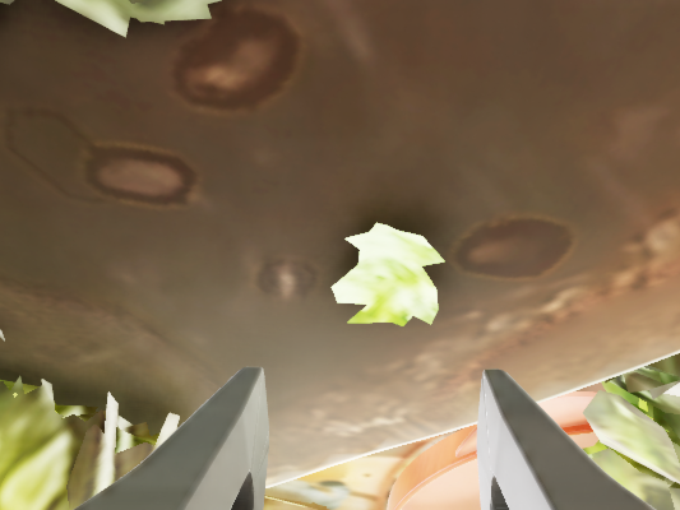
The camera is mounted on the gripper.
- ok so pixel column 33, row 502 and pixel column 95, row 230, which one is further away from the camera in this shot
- Pixel column 33, row 502.
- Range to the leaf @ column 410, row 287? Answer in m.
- 0.121 meters.
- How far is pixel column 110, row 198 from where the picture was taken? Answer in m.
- 0.109 meters.
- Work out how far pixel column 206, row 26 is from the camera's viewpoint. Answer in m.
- 0.088 meters.
